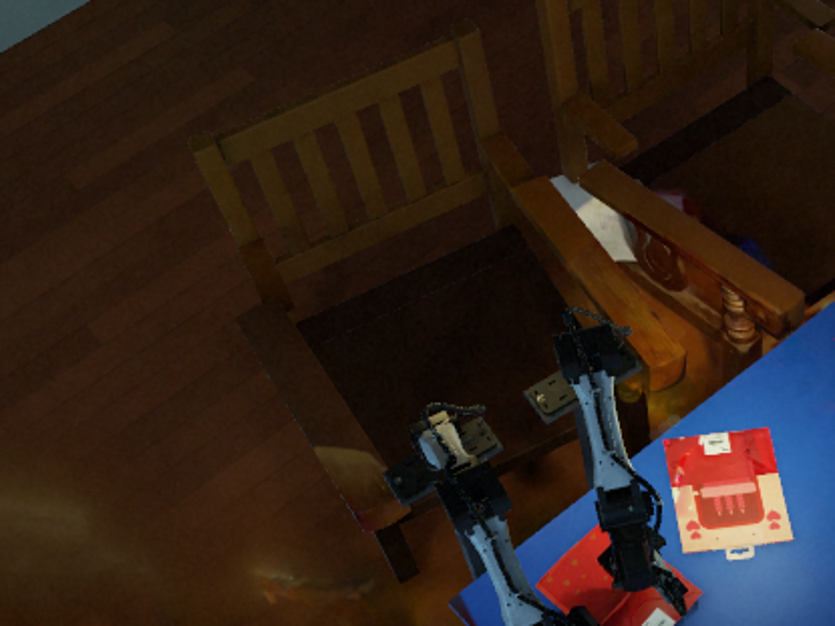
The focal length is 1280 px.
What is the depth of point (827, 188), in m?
2.96
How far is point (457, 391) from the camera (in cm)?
279.4
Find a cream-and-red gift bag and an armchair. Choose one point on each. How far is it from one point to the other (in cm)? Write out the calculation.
Cream-and-red gift bag: pixel (723, 516), depth ≈ 226.3 cm
Armchair: pixel (785, 226), depth ≈ 291.8 cm
Offset across the image ≈ 65.2 cm
Depth offset = 291.8 - 226.3 = 65.5 cm
Straight-line distance = √(offset across the image² + depth offset²) = √(65.2² + 65.5²) = 92.4 cm
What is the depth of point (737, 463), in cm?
231.7
